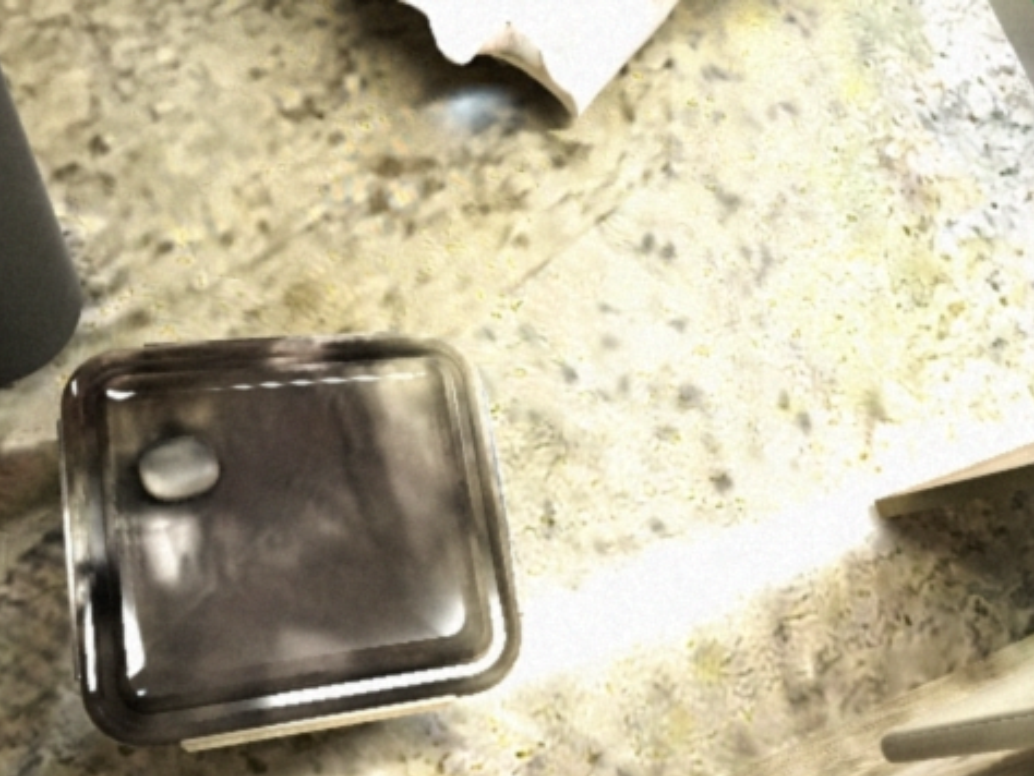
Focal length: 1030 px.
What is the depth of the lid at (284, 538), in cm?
28.8
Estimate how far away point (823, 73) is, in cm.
50.8
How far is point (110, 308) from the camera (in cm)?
37.7
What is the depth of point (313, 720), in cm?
29.1
